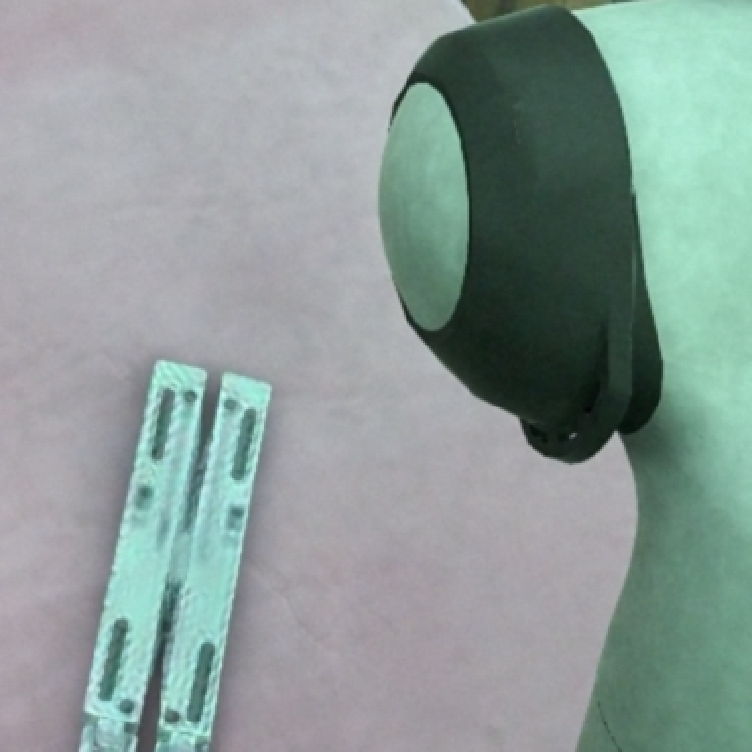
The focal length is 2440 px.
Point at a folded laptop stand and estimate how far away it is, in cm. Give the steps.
Position in the image: (174, 599)
Edges: (114, 554), (238, 576)
Span in the image = √((238 - 114)² + (576 - 554)²) = 126 px
Real span ≈ 6.6 cm
Depth = focal length × real span / span in the image = 2440 × 6.6 / 126 = 127.8 cm
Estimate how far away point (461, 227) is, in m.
0.62
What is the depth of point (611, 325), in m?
0.61
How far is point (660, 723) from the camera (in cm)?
64.5
